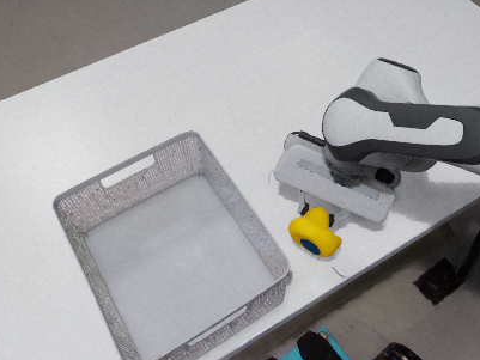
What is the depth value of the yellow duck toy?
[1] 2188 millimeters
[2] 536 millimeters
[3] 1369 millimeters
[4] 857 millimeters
[4]
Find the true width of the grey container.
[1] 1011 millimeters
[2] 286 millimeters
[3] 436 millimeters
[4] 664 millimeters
[2]
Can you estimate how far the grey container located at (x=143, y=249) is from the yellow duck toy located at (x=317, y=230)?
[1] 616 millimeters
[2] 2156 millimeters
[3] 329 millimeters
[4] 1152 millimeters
[3]
